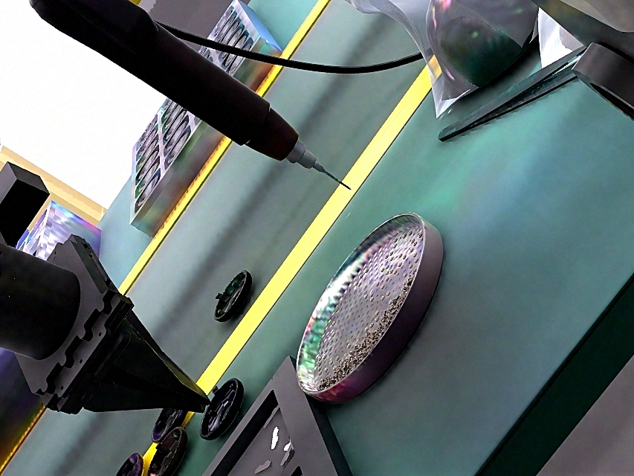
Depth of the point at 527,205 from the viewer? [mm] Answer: 542 millimeters
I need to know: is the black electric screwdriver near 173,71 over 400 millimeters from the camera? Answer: yes
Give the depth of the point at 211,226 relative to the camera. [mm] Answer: 1077 millimeters
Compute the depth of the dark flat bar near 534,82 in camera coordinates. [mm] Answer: 598 millimeters
